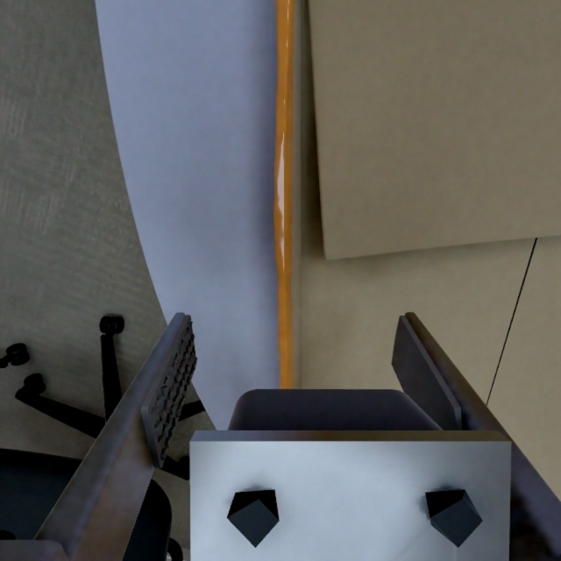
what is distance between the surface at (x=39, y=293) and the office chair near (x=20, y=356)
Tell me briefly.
Close to 21.8 cm.
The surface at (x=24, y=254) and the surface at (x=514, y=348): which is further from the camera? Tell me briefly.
The surface at (x=24, y=254).
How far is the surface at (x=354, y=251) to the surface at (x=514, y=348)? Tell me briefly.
Roughly 13.2 cm.
